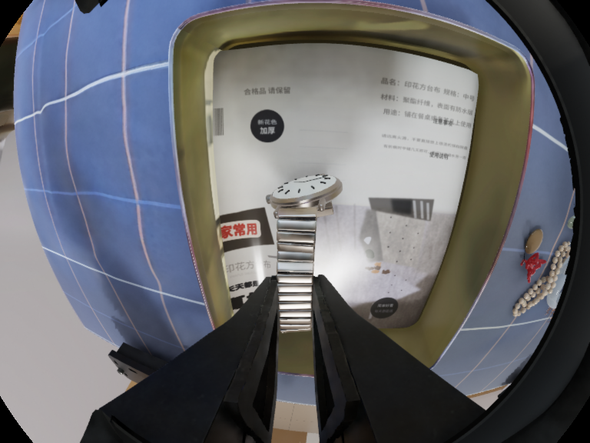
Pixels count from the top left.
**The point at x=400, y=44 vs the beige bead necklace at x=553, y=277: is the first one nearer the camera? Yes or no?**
yes

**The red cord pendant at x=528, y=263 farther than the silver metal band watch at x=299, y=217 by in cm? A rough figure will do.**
The red cord pendant at x=528, y=263 is farther by 4 cm.

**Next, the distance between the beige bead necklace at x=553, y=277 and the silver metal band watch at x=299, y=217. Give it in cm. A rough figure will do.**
It's about 26 cm.

